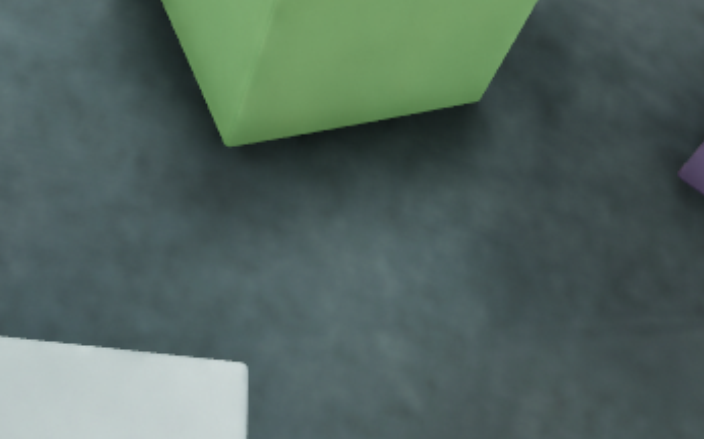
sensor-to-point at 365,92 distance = 27.4 centimeters
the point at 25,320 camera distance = 23.1 centimeters
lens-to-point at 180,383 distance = 15.4 centimeters
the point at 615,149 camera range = 30.4 centimeters
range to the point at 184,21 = 28.0 centimeters
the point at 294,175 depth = 27.2 centimeters
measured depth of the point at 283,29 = 24.2 centimeters
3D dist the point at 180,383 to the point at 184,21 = 14.6 centimeters
